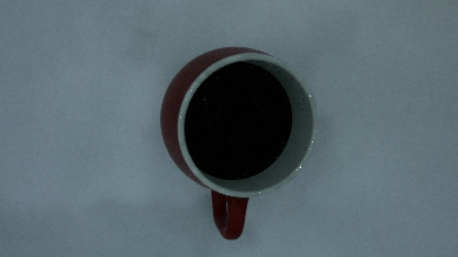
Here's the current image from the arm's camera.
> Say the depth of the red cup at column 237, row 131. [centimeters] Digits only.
21.8
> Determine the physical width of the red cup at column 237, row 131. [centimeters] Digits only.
8.7
